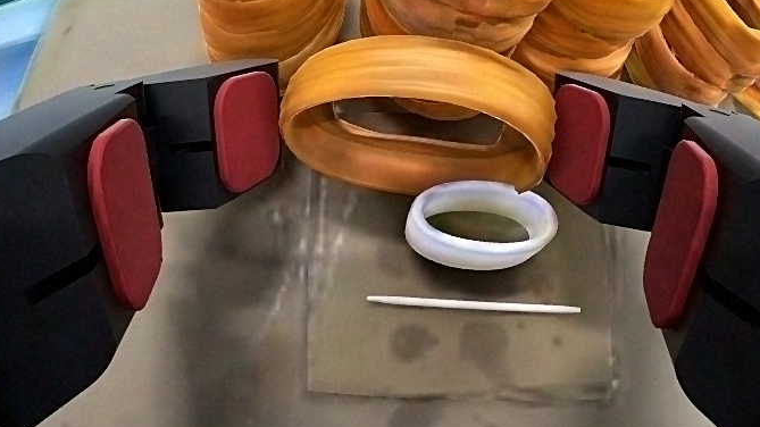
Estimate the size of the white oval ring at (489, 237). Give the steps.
Real size ~ 5.3 cm
Edges: (405, 225), (557, 225)
Size in the image = 557 - 405 = 152 px
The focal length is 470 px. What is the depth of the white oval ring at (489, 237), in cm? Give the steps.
Distance = focal length * real size / size in the image = 470 * 5.3 / 152 = 16.4 cm
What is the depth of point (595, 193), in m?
0.127
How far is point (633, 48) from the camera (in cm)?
20.3
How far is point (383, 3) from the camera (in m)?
0.144
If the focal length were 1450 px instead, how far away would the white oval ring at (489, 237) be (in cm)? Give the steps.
Distance = focal length * real size / size in the image = 1450 * 5.3 / 152 = 50.6 cm
